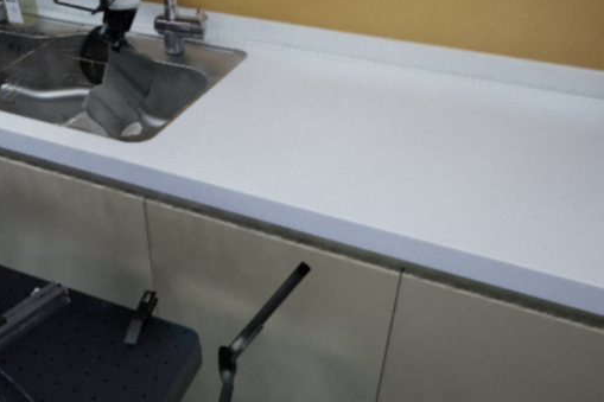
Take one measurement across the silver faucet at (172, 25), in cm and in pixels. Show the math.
Physical size ≈ 11.9 cm
Edge pixels: (170, 54), (175, 4)
Apparent size = √((175 − 170)² + (54 − 4)²) = 50 px
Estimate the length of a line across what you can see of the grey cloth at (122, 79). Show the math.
Physical size ≈ 19.6 cm
Edge pixels: (104, 130), (133, 49)
Apparent size = √((133 − 104)² + (130 − 49)²) = 86 px
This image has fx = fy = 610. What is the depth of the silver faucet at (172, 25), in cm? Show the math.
Depth = focal length × physical size ÷ apparent size = 610 × 11.9 ÷ 50 = 145.2 cm
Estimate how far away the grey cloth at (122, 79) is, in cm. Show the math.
Depth = focal length × physical size ÷ apparent size = 610 × 19.6 ÷ 86 = 139.0 cm
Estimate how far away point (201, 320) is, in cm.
125.9
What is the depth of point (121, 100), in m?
1.39
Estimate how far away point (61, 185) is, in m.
1.22
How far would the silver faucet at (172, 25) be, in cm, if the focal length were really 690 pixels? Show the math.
Depth = focal length × physical size ÷ apparent size = 690 × 11.9 ÷ 50 = 164.2 cm
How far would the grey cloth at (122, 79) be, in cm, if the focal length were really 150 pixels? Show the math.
Depth = focal length × physical size ÷ apparent size = 150 × 19.6 ÷ 86 = 34.2 cm
